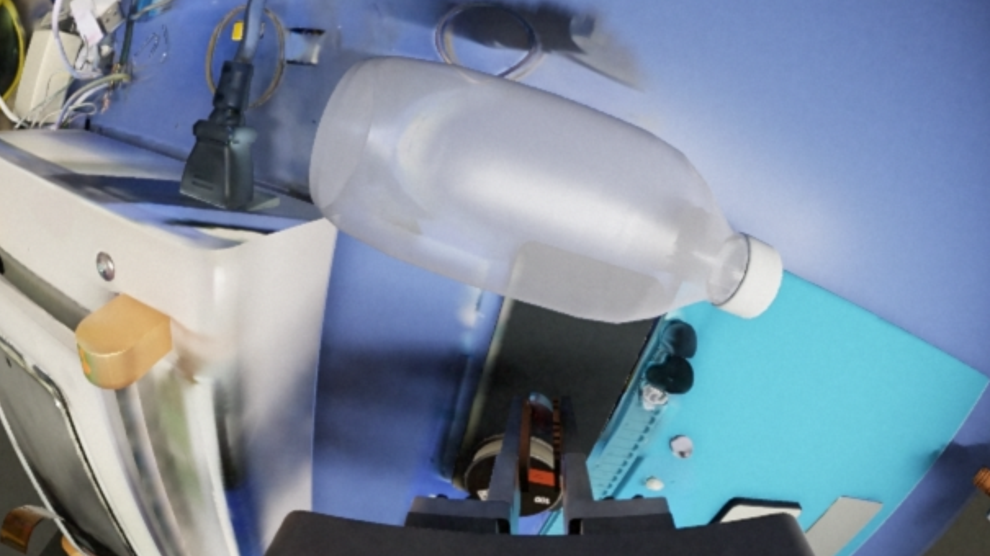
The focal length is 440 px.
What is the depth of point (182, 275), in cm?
8.0
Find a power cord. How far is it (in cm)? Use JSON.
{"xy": [210, 175], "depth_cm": 10.6}
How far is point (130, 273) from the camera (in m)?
0.079
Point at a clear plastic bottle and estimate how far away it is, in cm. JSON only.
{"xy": [571, 180], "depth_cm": 11.1}
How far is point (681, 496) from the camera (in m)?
0.236
